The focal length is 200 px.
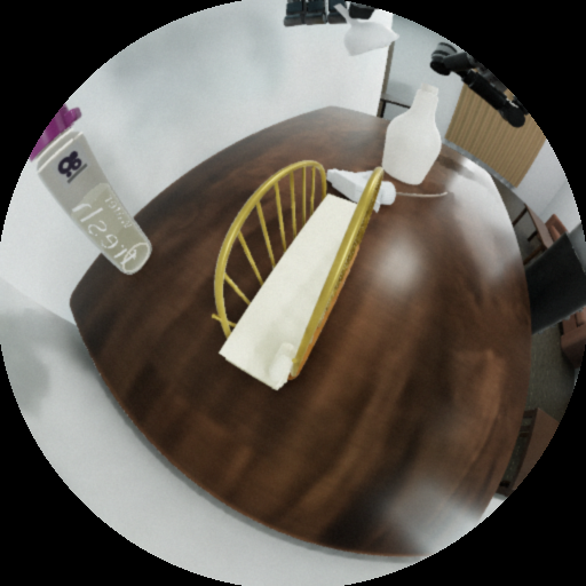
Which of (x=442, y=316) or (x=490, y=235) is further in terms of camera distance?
(x=490, y=235)

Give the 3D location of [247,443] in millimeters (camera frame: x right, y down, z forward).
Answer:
(-33, 111, 120)

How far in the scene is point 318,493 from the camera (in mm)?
100

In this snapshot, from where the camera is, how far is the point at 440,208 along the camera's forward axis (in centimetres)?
23.8

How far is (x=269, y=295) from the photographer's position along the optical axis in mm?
116

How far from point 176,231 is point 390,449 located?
308 millimetres

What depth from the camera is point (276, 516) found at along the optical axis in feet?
0.29

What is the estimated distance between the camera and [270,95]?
1.042 feet

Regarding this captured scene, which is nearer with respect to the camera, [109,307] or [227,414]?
[227,414]

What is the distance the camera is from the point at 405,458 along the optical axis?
0.11m

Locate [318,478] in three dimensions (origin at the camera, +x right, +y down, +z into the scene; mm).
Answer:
(19, 137, 106)

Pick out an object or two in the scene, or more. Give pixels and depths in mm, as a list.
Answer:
- gold wire napkin holder (252, 202): 74 mm

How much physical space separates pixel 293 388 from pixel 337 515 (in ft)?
0.39

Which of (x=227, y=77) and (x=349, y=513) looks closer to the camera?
(x=349, y=513)

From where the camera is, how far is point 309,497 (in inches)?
3.87

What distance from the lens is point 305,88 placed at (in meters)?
0.38

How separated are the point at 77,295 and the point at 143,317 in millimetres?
161

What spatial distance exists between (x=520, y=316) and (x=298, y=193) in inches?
14.13
